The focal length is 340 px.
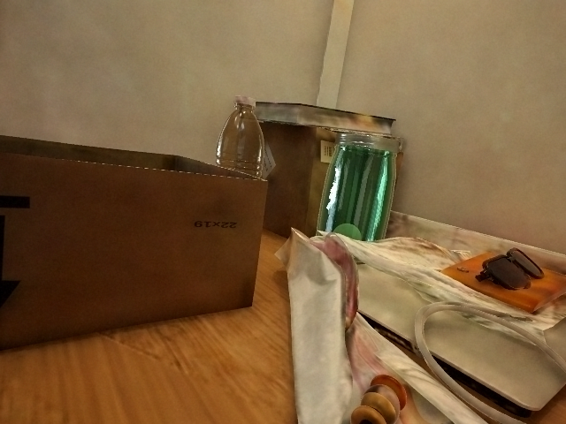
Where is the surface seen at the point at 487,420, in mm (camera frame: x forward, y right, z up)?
(189, 114, -116)

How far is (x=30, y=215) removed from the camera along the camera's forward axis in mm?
175

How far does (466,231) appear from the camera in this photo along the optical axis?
20.51 inches

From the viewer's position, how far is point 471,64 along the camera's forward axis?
533mm

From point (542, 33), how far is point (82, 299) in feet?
2.020

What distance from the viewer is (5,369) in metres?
0.171

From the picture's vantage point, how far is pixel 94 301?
0.206 metres

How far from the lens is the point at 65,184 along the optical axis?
0.181 meters

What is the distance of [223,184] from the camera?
23.7 centimetres

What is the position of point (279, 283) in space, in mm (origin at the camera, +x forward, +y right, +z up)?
(342, -3, -73)

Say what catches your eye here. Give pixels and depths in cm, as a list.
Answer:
- orange case (541, 291): 33.6 cm
- colourful publication (326, 119): 51.1 cm

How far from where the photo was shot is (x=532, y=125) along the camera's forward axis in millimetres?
467

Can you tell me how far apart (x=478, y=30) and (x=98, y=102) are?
23.17 inches

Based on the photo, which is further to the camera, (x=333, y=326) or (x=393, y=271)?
(x=393, y=271)

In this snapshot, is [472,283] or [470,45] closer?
[472,283]

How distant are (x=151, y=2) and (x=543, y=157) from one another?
1.974 ft

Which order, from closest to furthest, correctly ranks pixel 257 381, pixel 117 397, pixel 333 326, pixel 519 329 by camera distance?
pixel 117 397
pixel 257 381
pixel 333 326
pixel 519 329

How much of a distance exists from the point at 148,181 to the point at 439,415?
0.208m
